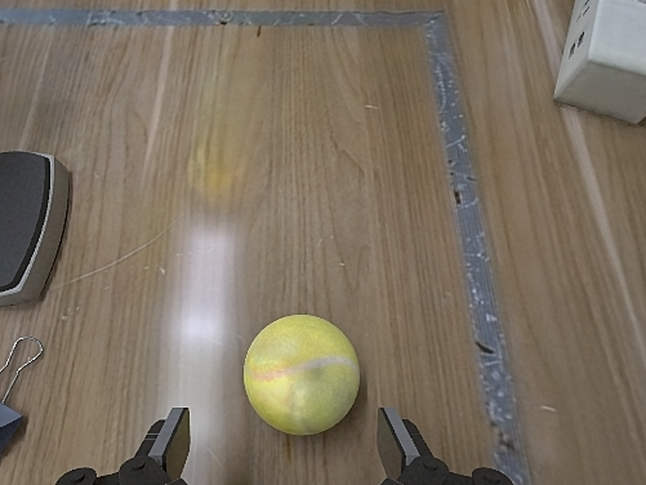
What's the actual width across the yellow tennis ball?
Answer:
approx. 6.3 cm
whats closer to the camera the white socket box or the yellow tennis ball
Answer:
the yellow tennis ball
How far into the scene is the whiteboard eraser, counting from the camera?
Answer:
approx. 28.8 cm
